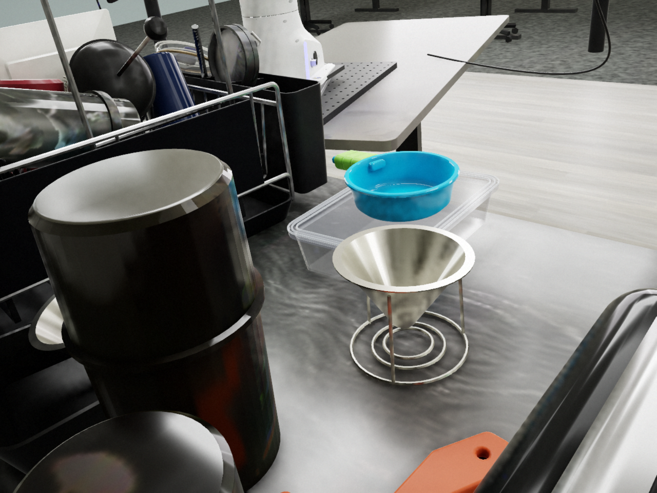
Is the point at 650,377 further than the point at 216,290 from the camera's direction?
No

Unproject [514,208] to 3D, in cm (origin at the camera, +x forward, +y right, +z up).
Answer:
(245.4, 76.0, 15.4)

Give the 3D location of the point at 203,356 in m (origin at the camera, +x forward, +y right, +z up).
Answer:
(0.330, -0.069, -0.060)

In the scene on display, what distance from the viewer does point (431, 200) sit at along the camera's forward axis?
1.929 feet

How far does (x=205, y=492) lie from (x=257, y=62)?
62.5 centimetres

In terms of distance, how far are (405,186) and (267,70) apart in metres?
0.60

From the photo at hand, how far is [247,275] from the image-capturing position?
347 mm

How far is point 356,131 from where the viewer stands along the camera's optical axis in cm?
103.7

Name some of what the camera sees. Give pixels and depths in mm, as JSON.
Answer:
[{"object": "metal coffee dripper", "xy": [399, 265], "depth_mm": 499}, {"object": "blue toy pan", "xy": [425, 178], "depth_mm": 670}]

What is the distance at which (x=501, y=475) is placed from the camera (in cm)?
16.5

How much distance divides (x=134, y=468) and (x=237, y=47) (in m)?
0.62

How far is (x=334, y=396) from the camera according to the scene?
462mm

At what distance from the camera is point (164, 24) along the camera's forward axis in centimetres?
59.3

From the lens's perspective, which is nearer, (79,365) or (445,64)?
(79,365)

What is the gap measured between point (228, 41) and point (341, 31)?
1.29m

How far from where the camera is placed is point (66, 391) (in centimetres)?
49.5

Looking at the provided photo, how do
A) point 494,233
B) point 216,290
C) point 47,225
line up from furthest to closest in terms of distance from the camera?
point 494,233
point 216,290
point 47,225

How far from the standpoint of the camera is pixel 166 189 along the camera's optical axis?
1.026 feet
